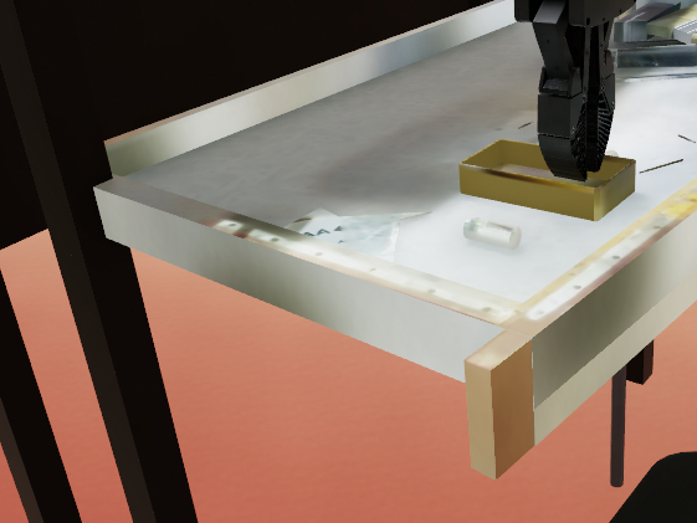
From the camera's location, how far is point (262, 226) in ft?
2.049

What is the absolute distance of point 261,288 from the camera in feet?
2.034

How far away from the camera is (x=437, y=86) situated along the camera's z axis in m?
0.997

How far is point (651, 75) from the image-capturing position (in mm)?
932

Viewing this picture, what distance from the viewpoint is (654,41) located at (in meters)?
1.017

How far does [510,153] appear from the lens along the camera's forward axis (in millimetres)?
747

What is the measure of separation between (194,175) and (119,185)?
4.34 inches

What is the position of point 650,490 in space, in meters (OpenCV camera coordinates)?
(0.363, 0.275, 1.077)

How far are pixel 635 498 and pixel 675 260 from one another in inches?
23.40

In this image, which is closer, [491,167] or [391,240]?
[391,240]

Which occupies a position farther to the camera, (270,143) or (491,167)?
(270,143)

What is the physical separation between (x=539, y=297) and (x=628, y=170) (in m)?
0.217

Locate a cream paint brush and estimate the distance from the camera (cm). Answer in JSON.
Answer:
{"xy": [696, 19], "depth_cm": 100.9}

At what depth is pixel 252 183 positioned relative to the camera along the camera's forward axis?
0.796 metres

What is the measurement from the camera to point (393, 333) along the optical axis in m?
0.539

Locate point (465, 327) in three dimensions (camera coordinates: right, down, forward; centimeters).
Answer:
(6.4, 3.6, 49.2)

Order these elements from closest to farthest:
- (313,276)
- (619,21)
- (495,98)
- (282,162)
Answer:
1. (313,276)
2. (282,162)
3. (495,98)
4. (619,21)

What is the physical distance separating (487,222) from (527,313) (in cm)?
15.8
